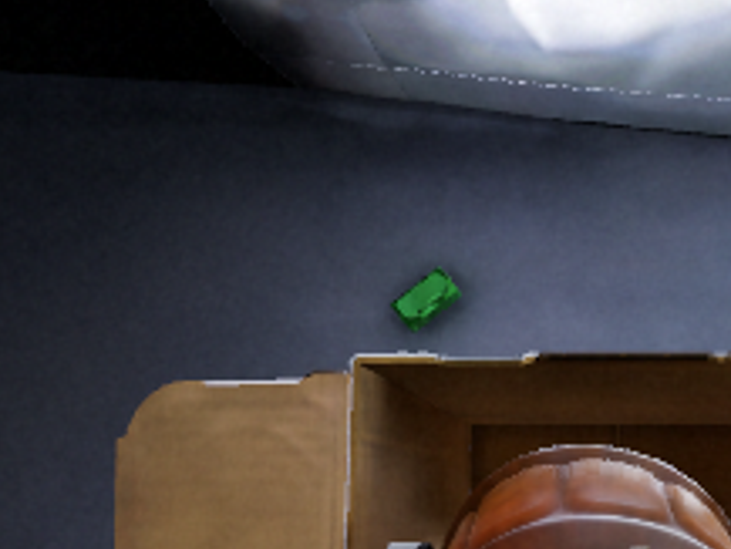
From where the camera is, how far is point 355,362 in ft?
0.576

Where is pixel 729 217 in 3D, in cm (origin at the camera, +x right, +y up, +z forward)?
(18.6, 3.4, 31.4)

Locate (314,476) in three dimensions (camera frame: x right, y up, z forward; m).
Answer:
(-0.011, -0.050, 0.167)

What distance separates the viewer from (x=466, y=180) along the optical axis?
36.4cm

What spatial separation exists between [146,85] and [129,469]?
289mm

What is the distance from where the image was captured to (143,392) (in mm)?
383

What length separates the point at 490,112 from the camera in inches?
14.63

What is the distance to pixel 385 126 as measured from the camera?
0.387m

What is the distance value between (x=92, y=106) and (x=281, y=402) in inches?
12.13

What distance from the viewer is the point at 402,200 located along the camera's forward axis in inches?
14.63

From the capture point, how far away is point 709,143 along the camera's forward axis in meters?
0.329

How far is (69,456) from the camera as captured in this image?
0.384 m

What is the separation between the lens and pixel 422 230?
1.191 ft

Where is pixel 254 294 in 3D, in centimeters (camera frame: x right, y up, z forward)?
(-4.9, -1.4, 38.1)
